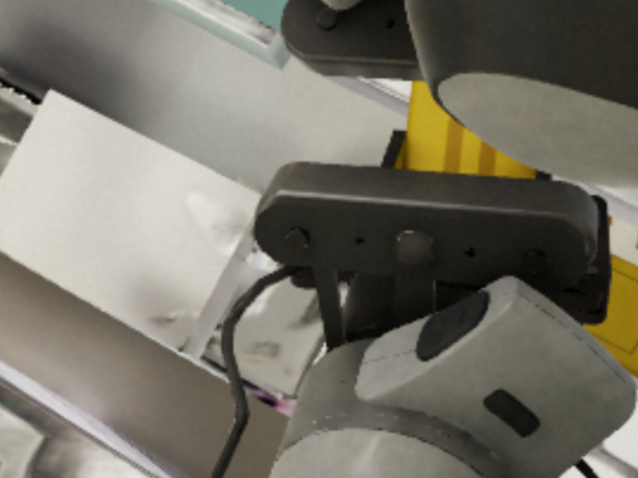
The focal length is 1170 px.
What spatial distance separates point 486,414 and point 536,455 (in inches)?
0.96

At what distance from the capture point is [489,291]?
1.342 feet

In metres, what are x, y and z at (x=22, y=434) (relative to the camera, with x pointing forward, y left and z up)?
(0.756, 0.193, -0.127)

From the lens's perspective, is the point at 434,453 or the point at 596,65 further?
the point at 434,453

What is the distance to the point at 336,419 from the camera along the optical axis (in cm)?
41.2

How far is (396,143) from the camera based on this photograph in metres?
0.592

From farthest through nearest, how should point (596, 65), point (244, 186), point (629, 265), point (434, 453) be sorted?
1. point (629, 265)
2. point (244, 186)
3. point (434, 453)
4. point (596, 65)

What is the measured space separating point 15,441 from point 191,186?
8.28 inches

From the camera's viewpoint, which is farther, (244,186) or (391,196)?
(244,186)

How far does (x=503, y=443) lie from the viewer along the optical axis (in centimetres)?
41.4

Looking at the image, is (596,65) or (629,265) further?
(629,265)

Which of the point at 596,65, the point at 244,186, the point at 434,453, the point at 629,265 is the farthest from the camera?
the point at 629,265

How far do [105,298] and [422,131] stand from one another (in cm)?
22.5

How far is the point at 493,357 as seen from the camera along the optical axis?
399mm

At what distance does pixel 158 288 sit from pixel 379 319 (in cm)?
26.7

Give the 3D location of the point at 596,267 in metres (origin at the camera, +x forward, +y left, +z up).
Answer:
(0.507, -0.117, -0.012)

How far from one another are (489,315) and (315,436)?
0.242 ft

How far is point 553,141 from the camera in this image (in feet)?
0.908

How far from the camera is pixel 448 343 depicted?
1.320ft

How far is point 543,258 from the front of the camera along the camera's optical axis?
408 millimetres

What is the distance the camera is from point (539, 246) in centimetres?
40.9

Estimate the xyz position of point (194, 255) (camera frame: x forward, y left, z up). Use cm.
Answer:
(69.4, 7.4, -1.0)
